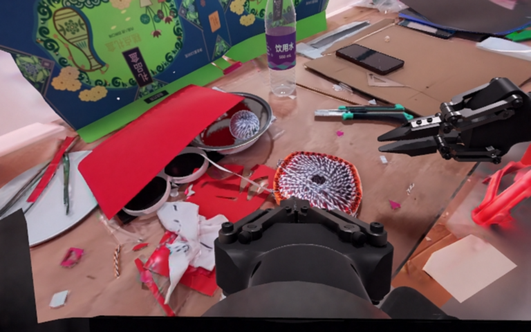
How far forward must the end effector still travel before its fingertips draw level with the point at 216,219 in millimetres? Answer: 75mm
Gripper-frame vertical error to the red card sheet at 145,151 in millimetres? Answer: 28mm up
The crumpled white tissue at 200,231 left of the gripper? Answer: yes
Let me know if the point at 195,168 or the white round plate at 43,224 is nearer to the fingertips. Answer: the point at 195,168
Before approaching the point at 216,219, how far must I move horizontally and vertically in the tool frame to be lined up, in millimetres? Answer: 103mm left and 57mm down
